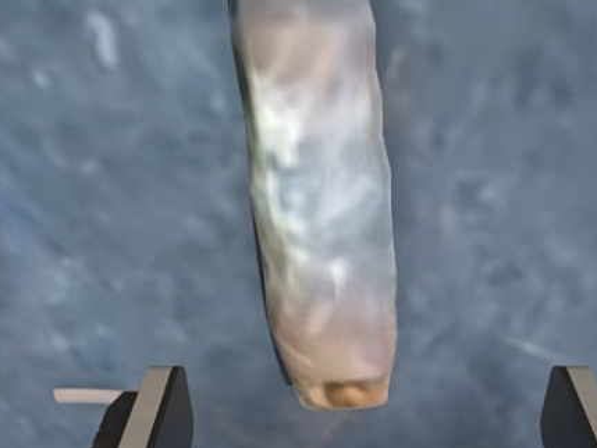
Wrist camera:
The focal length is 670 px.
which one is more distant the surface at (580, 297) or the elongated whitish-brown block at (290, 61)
surface at (580, 297)
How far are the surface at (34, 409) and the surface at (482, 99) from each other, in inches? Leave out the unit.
8.7
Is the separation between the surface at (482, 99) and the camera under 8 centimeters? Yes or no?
no
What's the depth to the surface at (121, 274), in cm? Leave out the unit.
25.4
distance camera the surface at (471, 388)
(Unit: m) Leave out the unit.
0.268
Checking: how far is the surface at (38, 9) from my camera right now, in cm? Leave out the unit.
20.9
